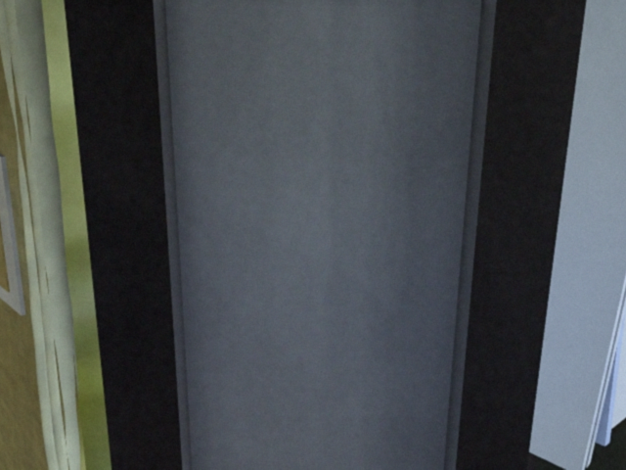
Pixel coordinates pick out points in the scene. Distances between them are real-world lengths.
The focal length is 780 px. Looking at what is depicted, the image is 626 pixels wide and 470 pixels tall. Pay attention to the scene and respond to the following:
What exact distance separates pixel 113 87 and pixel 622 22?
20.5cm

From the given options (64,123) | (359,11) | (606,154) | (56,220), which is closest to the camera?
(359,11)

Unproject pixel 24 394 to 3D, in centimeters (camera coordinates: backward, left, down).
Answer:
(-18.5, 6.9, 3.8)

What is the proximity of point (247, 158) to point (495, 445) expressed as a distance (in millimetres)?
16

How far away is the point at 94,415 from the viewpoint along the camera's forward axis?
32.2 centimetres

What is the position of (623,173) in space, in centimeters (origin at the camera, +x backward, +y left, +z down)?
(-21.6, -8.6, -1.7)

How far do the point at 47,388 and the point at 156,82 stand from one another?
0.158 m

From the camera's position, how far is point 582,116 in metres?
0.218

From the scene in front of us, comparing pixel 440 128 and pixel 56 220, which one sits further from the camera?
pixel 56 220

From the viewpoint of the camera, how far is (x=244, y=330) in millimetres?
33

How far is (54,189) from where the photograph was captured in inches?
5.92

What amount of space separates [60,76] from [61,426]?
0.620 feet

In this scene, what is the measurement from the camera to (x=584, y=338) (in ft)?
0.780

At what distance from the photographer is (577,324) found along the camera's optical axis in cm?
23.8

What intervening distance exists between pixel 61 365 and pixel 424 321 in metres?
0.146

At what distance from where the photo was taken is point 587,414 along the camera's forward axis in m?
0.245

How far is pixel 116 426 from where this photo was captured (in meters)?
0.032

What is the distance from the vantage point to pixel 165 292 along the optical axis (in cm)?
3.0

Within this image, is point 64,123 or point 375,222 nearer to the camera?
point 375,222

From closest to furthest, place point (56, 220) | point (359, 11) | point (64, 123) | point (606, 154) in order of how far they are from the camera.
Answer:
point (359, 11), point (56, 220), point (606, 154), point (64, 123)

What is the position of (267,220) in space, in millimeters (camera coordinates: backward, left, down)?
(-31, 2, -1)

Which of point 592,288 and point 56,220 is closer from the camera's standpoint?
point 56,220
